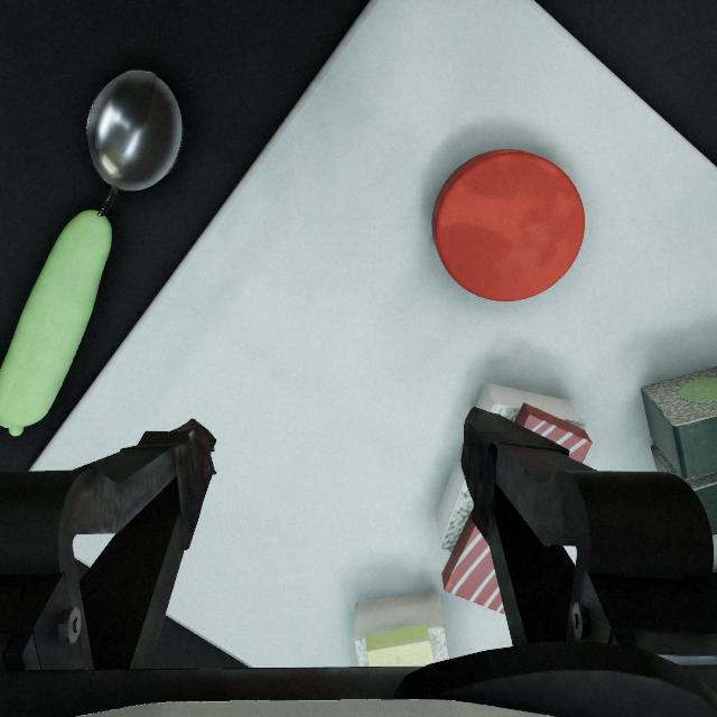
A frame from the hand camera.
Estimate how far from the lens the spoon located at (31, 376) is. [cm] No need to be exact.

28 centimeters

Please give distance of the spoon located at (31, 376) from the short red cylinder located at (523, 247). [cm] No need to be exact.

18 centimeters

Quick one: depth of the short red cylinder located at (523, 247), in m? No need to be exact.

0.26 meters

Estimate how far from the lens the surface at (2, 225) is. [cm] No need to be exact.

29 centimeters

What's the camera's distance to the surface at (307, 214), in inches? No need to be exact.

11 inches

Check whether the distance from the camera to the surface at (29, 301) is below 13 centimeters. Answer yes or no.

No

